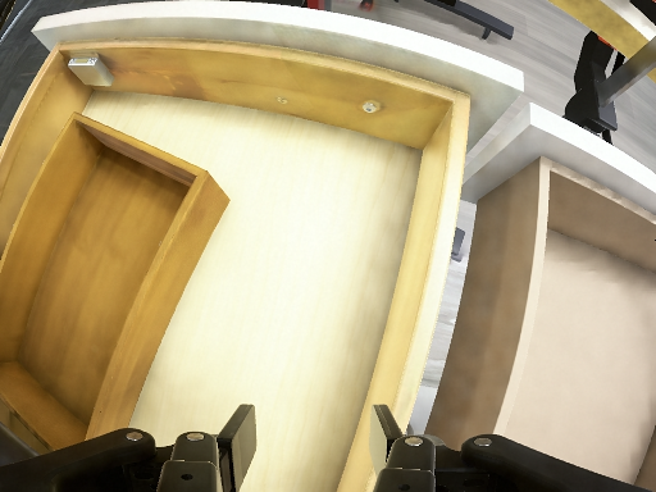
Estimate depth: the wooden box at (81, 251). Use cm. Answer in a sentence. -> The z-distance from the camera to the wooden box at (81, 251) is 24.5 cm.
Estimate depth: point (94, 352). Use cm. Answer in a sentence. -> The z-distance from the camera to point (94, 352) is 23.0 cm.
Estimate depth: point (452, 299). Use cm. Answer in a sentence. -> The z-distance from the camera to point (452, 299) is 101.0 cm.
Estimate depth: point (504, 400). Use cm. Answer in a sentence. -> The z-distance from the camera to point (504, 400) is 17.2 cm.
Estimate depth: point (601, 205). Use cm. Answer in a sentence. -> The z-distance from the camera to point (601, 205) is 21.1 cm.
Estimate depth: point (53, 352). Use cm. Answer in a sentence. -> The z-distance from the camera to point (53, 352) is 22.7 cm.
